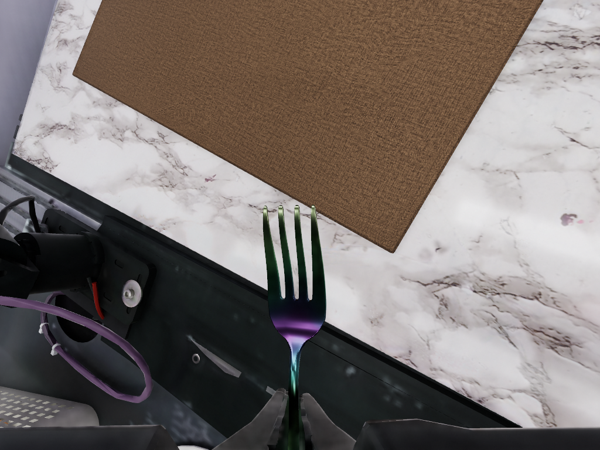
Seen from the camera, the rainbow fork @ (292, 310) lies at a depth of 12.0 cm.
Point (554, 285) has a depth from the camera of 18.2 cm.
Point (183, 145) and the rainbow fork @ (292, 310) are 25.3 cm apart.
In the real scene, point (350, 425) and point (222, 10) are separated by 41.4 cm, point to point.
